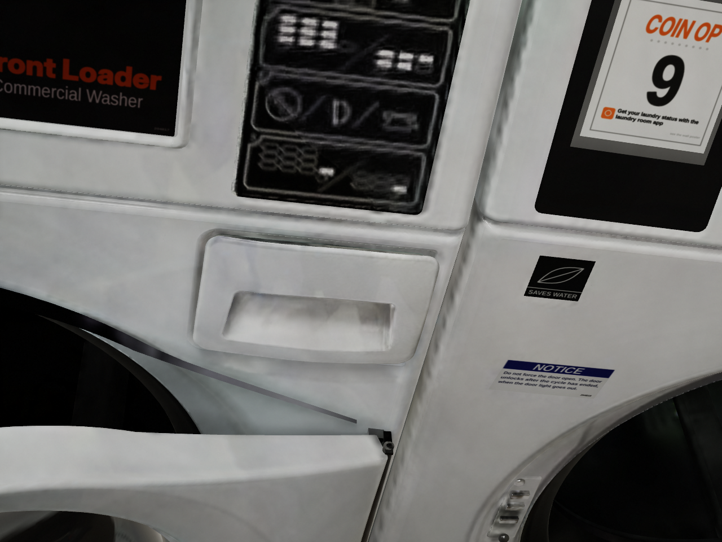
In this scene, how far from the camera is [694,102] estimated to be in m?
0.650

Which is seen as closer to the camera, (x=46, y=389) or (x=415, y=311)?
(x=415, y=311)

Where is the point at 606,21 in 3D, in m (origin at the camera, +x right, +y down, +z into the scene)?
(0.134, -0.135, 0.622)

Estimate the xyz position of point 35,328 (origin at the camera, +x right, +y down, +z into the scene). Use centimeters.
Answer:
(-38.4, 6.8, 134.9)

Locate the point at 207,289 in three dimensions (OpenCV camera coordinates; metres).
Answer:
(-0.091, 0.011, 0.682)

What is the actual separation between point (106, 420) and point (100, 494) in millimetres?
564

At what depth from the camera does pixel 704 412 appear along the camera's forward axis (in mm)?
1343

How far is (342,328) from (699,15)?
282 millimetres

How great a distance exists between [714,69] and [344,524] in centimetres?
38.7

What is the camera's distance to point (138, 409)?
1243mm

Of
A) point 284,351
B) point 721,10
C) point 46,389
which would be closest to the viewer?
point 721,10

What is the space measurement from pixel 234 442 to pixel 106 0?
0.278 metres

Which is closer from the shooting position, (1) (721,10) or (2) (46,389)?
(1) (721,10)

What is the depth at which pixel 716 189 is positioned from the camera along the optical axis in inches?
26.81

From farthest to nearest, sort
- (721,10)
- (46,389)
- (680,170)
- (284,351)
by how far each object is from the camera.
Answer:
1. (46,389)
2. (284,351)
3. (680,170)
4. (721,10)

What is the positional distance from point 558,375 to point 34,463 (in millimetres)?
354

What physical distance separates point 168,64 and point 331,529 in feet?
1.150

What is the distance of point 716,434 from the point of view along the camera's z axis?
1.318 meters

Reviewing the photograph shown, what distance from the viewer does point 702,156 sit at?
668 mm

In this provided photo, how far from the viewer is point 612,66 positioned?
635mm

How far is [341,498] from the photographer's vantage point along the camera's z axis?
0.763 meters

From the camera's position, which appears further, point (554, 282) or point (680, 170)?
point (554, 282)

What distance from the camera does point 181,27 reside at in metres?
0.588
